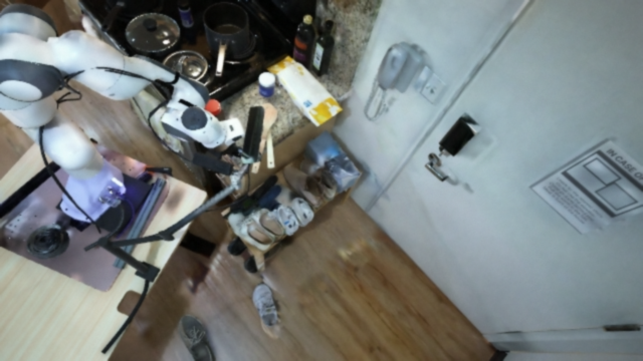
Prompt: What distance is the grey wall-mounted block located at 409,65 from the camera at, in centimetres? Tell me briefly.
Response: Looks like 128 cm.

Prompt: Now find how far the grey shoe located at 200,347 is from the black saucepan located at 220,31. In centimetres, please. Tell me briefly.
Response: Best guess: 152 cm.

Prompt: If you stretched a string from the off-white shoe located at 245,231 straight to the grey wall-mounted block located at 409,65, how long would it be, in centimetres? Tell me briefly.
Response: That's roughly 97 cm.

